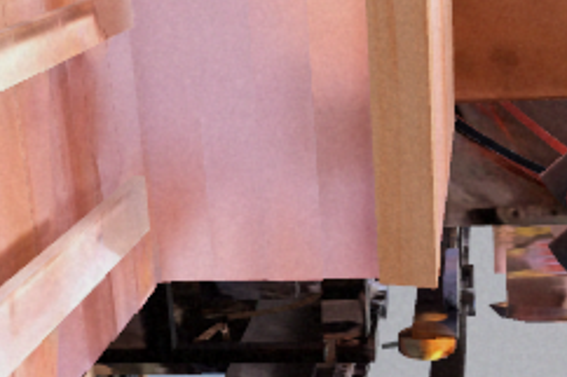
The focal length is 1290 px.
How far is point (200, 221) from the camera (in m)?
0.65
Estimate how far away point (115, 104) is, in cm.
59.5
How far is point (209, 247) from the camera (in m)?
0.65
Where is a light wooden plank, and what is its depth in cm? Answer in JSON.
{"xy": [406, 148], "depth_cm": 61.0}
